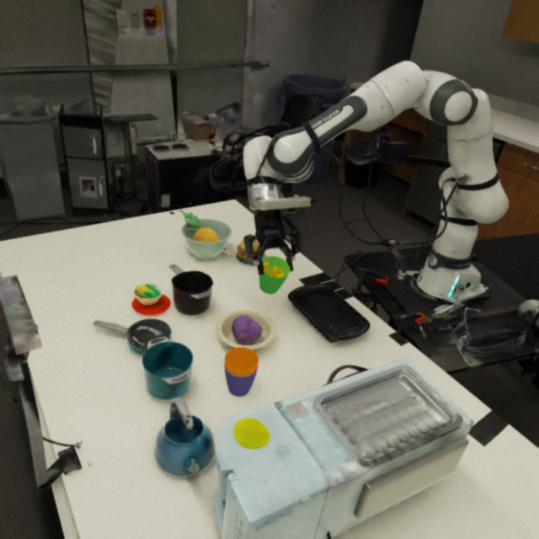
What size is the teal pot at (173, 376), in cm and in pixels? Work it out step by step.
Real size ~ 14.4 cm
Edge pixels: (167, 337), (167, 400)
Apparent size = 400 - 337 = 63 px
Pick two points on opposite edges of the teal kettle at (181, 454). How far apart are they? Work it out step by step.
Real size ~ 11.8 cm
Edge pixels: (173, 475), (197, 417)
Apparent size = sqrt((197 - 173)**2 + (475 - 417)**2) = 63 px
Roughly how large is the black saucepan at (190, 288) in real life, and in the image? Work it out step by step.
Real size ~ 10.9 cm
Edge pixels: (172, 291), (212, 286)
Apparent size = sqrt((212 - 172)**2 + (291 - 286)**2) = 40 px
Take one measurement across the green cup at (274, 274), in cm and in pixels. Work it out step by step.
Real size ~ 9.8 cm
Edge pixels: (270, 293), (278, 257)
Apparent size = sqrt((278 - 270)**2 + (293 - 257)**2) = 37 px
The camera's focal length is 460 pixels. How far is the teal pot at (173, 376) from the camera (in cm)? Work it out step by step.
Depth = focal length * real size / apparent size = 460 * 14.4 / 63 = 105.1 cm
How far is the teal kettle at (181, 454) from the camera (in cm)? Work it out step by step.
Depth = focal length * real size / apparent size = 460 * 11.8 / 63 = 86.2 cm
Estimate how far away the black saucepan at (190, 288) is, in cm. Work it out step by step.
Depth = focal length * real size / apparent size = 460 * 10.9 / 40 = 125.3 cm
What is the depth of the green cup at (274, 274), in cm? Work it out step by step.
Depth = focal length * real size / apparent size = 460 * 9.8 / 37 = 121.8 cm
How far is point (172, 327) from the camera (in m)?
1.265
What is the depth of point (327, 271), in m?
3.029
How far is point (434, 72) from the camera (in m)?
1.149
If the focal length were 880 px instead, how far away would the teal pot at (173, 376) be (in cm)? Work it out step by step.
Depth = focal length * real size / apparent size = 880 * 14.4 / 63 = 201.1 cm
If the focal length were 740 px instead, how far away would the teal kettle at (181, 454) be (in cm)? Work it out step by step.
Depth = focal length * real size / apparent size = 740 * 11.8 / 63 = 138.6 cm
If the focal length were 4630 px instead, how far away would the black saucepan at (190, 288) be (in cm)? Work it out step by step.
Depth = focal length * real size / apparent size = 4630 * 10.9 / 40 = 1261.7 cm
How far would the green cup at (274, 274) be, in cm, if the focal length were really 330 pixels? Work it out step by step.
Depth = focal length * real size / apparent size = 330 * 9.8 / 37 = 87.4 cm
